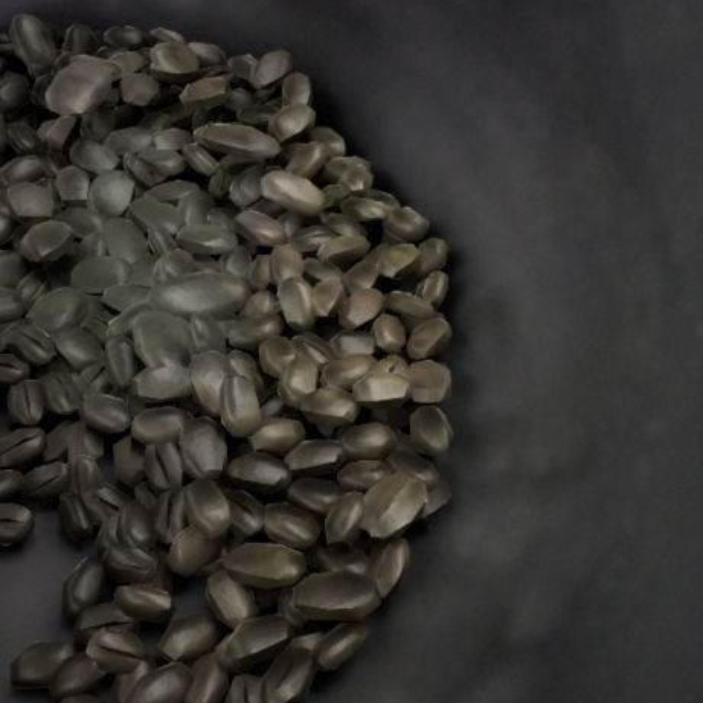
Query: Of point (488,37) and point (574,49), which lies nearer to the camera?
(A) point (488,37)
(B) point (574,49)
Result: (B)
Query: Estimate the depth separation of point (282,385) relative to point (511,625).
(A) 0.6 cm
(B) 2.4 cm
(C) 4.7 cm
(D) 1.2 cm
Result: (B)
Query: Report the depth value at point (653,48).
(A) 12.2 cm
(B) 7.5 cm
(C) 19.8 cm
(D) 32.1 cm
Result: (A)
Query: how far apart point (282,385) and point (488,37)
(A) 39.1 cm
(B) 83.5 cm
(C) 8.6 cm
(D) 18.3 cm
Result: (C)
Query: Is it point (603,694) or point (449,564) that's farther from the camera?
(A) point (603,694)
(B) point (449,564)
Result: (B)
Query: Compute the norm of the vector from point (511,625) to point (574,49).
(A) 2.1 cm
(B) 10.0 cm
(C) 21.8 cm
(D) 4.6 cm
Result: (B)
